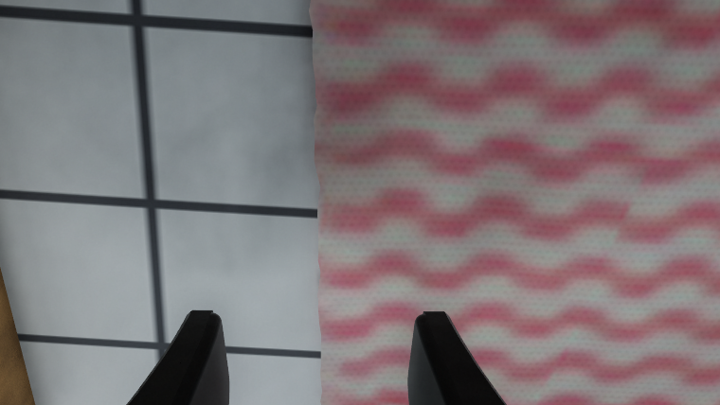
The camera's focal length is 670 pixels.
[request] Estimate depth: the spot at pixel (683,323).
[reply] 163 mm
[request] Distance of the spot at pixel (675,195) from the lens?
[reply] 145 mm
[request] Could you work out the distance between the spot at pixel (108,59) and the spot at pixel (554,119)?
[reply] 90 mm
